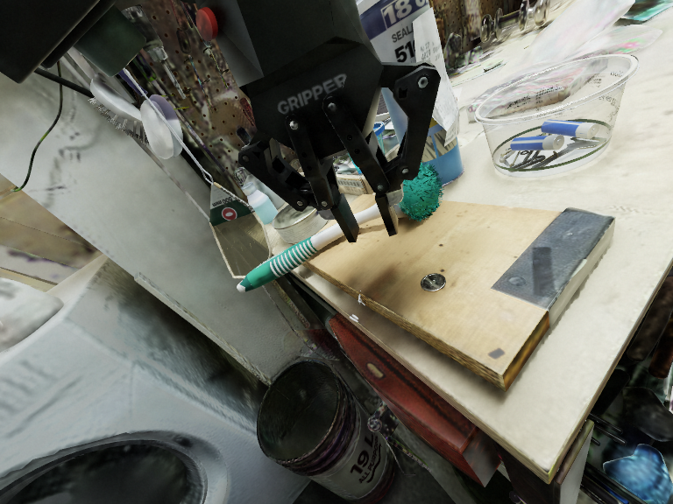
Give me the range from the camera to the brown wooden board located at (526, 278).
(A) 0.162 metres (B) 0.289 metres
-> A
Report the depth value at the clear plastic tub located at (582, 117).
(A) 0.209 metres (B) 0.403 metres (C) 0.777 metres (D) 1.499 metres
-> A
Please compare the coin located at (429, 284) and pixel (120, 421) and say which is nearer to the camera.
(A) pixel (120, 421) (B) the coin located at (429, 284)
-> B
